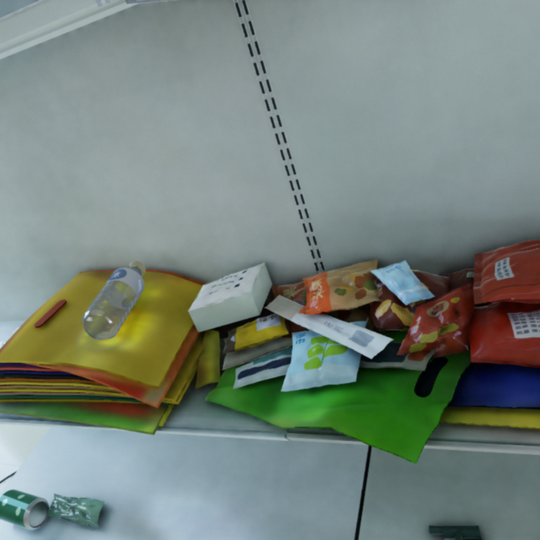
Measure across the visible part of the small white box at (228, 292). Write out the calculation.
Actual size ≈ 8.0 cm
Edges: (223, 277), (238, 321)
Apparent size = √((238 - 223)² + (321 - 277)²) = 46 px
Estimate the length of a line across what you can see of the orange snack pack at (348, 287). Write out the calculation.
Actual size ≈ 10.5 cm
Edges: (306, 298), (375, 281)
Apparent size = √((375 - 306)² + (298 - 281)²) = 71 px
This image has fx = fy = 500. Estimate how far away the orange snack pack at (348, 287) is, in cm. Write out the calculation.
Depth = focal length × actual size / apparent size = 500 × 10.5 / 71 = 73.9 cm
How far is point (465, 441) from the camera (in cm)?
55.1
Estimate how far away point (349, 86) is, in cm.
64.4
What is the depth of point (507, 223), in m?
0.683
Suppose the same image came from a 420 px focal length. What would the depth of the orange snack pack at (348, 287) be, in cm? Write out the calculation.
Depth = focal length × actual size / apparent size = 420 × 10.5 / 71 = 62.1 cm
